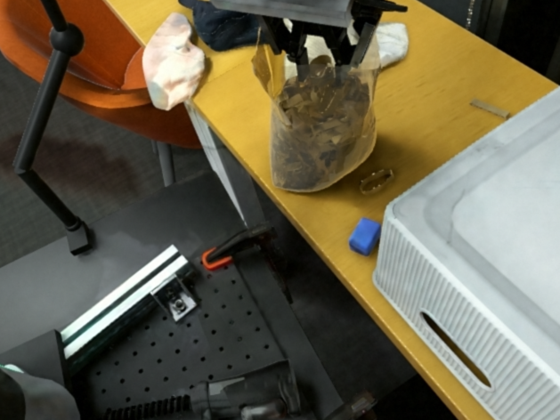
**Question:** Depth check: is the white storage box @ x=520, y=222 in front of the light pink cloth @ x=166, y=59 from the camera's point of view?
**Answer:** Yes

**Question:** Depth check: is the surface at x=272, y=312 in front of the surface at x=325, y=336 from the camera's point of view?
**Answer:** Yes

**Question:** Depth check: is the surface at x=377, y=390 in front of the surface at x=338, y=20 from the camera's point of view?
**Answer:** No

